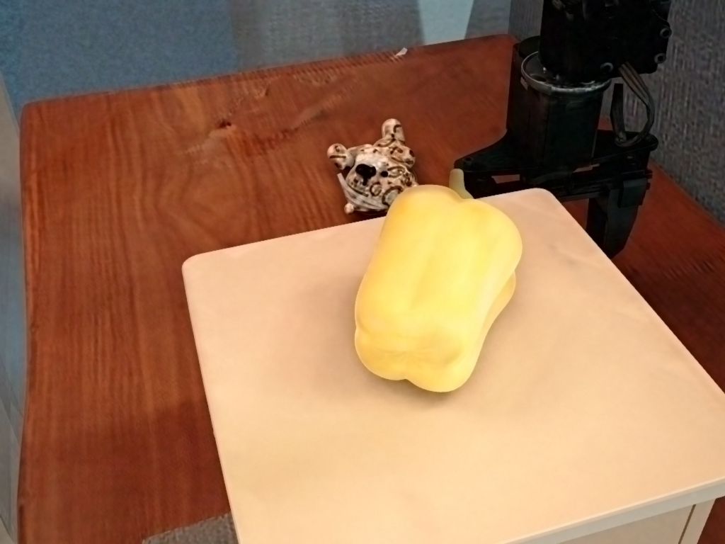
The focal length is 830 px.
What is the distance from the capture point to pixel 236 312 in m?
0.288

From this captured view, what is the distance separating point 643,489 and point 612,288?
8.5 centimetres

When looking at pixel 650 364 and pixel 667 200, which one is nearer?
pixel 650 364

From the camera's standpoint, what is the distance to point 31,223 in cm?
50.6

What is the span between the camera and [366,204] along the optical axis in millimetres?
488

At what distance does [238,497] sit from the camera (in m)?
0.228

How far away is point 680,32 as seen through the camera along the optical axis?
0.496 meters

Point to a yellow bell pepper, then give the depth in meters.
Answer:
[456, 296], 0.236 meters

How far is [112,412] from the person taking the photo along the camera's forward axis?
1.273ft

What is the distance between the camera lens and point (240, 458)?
0.782ft

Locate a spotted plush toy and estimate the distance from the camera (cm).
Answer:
[388, 168], 48.8 cm

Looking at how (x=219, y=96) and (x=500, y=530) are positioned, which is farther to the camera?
(x=219, y=96)

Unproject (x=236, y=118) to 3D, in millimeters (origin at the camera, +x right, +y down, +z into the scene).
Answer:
(-91, -110, 600)

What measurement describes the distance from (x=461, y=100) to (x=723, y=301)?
0.255 meters

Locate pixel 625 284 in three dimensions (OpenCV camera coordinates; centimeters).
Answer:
(9.3, 0.4, 29.5)

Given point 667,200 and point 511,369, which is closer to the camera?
point 511,369

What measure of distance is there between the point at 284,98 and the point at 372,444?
0.426m

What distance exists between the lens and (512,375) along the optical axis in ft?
0.859

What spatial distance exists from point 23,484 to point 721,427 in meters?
0.280
